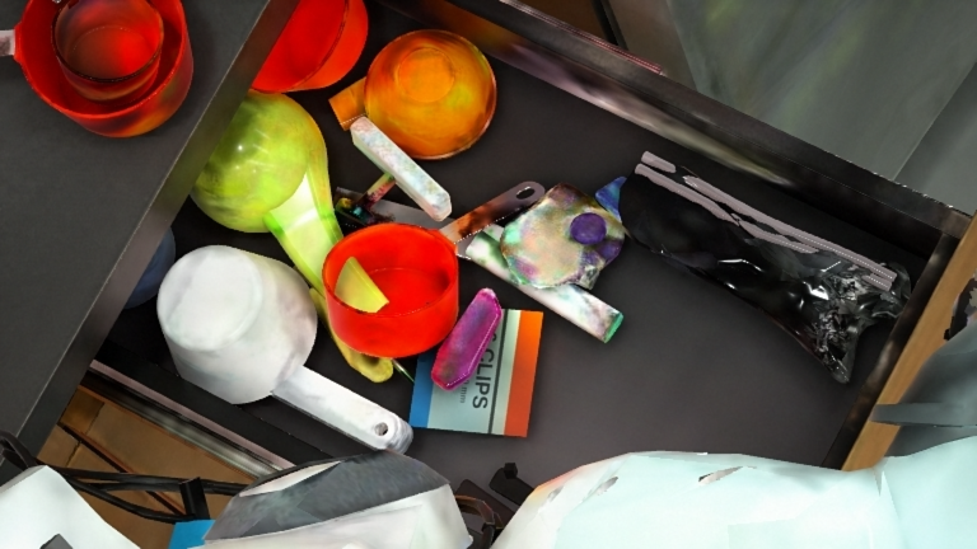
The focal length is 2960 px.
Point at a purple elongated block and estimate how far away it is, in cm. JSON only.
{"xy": [452, 359], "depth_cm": 161.8}
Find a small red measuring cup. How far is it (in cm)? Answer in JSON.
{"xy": [103, 62], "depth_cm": 156.5}
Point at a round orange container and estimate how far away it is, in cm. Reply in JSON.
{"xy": [415, 88], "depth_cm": 163.7}
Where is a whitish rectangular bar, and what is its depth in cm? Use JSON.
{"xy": [415, 182], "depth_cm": 163.0}
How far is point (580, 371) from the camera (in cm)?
163.9
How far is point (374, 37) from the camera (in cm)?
171.5
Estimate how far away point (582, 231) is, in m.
1.633
